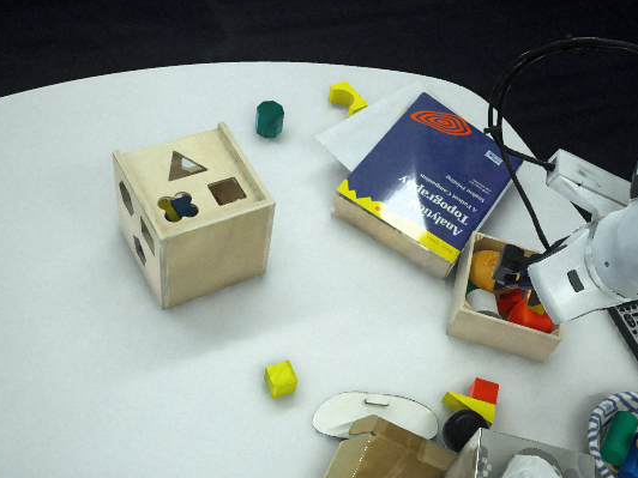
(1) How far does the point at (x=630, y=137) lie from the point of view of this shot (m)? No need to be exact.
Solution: about 2.44 m
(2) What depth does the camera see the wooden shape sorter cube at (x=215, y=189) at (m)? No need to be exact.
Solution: about 1.04 m
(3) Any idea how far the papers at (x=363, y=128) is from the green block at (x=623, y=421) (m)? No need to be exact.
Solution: about 0.52 m
